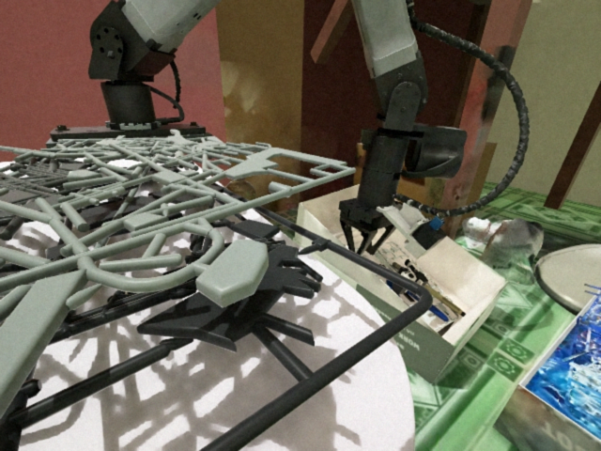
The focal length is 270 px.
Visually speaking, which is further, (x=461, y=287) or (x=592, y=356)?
(x=461, y=287)

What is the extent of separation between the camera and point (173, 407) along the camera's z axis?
2.73 inches

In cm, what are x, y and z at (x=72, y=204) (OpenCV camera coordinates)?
(-6.6, -0.6, 7.9)

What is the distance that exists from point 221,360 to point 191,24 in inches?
16.80

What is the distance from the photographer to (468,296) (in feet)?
1.55

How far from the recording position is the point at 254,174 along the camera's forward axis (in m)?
0.12

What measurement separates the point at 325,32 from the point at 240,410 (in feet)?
2.56

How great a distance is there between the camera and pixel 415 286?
0.07 m

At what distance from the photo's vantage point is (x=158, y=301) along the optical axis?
66 mm

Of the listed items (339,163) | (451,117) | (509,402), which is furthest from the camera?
(451,117)

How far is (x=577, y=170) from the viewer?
858 millimetres

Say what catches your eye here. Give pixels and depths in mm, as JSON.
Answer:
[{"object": "white plastic bag", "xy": [472, 230], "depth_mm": 725}, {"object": "black runner", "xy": [185, 314], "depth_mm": 59}, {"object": "grey runner", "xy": [28, 337], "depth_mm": 37}]

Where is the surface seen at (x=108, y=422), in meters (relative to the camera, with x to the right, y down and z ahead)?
(-0.047, 0.048, 0.066)

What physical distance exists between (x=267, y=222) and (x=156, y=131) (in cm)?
33.9

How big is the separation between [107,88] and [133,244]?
42.6cm

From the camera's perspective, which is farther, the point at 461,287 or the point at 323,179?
the point at 461,287

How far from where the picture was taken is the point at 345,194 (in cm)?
54.2

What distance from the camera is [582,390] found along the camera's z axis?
0.29 m
